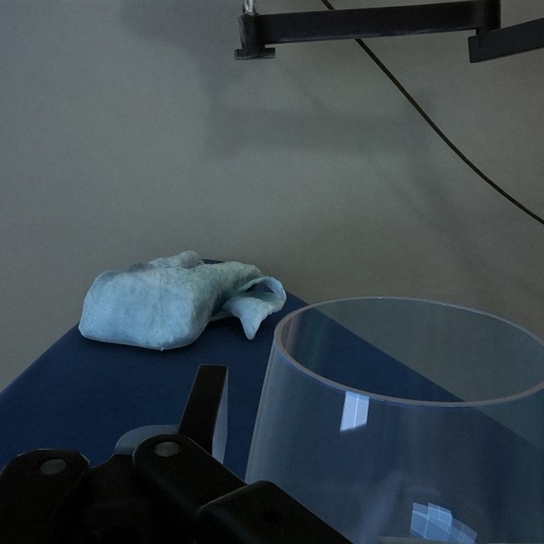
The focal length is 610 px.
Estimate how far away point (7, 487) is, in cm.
9.7
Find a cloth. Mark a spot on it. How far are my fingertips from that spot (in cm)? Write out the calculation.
Where the fingertips would meet: at (386, 385), depth ~ 16.7 cm
Cloth: at (159, 287), depth ~ 41.7 cm
Ahead = object depth - fingertip depth = 41.7 - 16.7 = 25.0 cm
Right of the fingertips ~ -10.8 cm
Down from the fingertips ~ -2.0 cm
Straight-line distance = sqrt(ahead**2 + right**2 + down**2) = sqrt(25.0**2 + (-10.8)**2 + (-2.0)**2) = 27.3 cm
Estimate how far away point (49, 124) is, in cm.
63.8
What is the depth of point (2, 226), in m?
0.65
